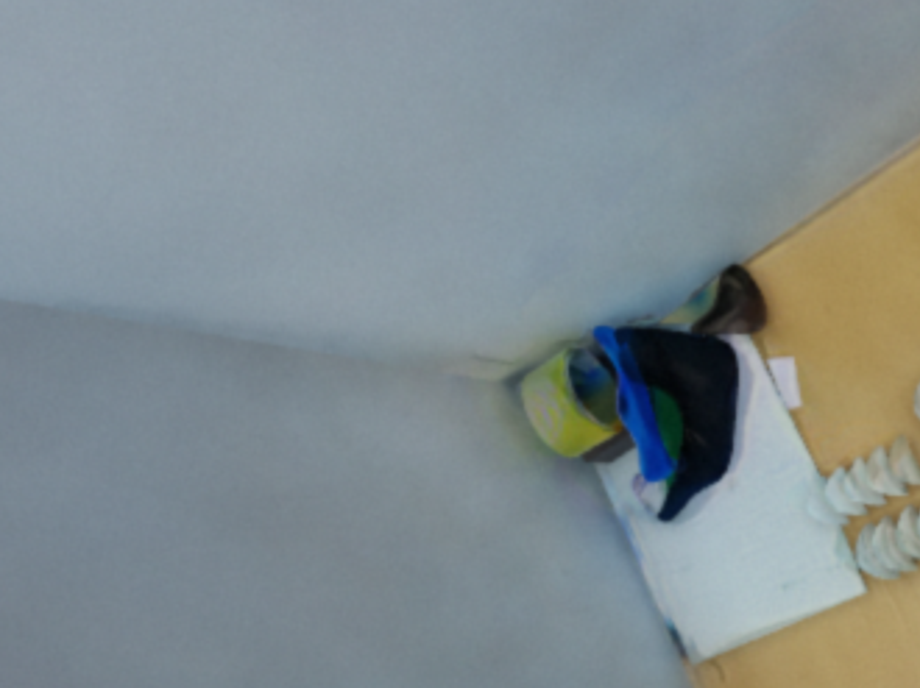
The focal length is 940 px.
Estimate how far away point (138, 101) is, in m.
0.43
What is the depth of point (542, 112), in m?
0.56
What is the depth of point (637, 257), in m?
0.76
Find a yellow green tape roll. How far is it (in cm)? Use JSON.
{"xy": [561, 402], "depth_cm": 77.8}
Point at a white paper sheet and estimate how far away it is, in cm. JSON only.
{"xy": [751, 536], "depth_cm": 80.0}
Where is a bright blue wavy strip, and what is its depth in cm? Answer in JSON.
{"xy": [650, 449], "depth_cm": 78.3}
